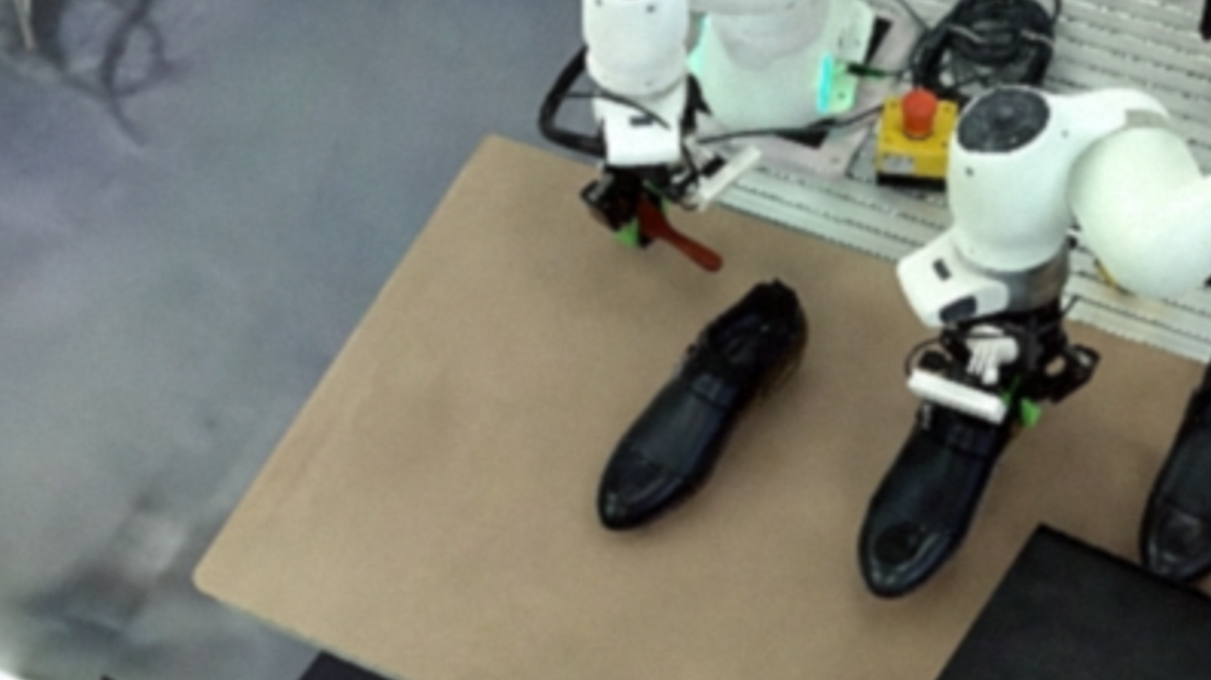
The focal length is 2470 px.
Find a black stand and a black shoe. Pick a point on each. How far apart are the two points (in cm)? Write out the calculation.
Black stand: pixel (1056, 654), depth ≈ 196.4 cm
Black shoe: pixel (761, 349), depth ≈ 226.8 cm
Offset across the image ≈ 29.4 cm
Depth offset = 226.8 − 196.4 = 30.4 cm
Total distance = √(offset across the image² + depth offset²) = √(29.4² + 30.4²) = 42.3 cm
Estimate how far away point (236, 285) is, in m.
3.606
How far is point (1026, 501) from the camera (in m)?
2.166
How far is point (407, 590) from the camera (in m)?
2.193
